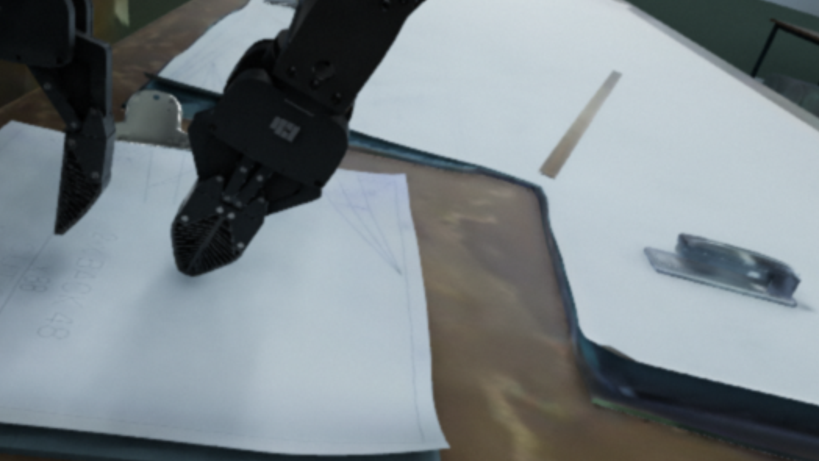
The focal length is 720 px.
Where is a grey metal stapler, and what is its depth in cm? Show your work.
Pixel: (710, 268)
Edge pixels: (717, 287), (729, 243)
Apparent size = sqrt((729 - 717)^2 + (287 - 243)^2) = 46 px
Actual size ≈ 4.7 cm
Distance = focal length * actual size / apparent size = 720 * 4.7 / 46 = 73.6 cm
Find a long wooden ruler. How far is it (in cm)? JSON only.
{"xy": [555, 163], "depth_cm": 93.9}
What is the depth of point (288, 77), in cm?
35.8
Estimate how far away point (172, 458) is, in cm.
35.6
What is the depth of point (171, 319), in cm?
45.0
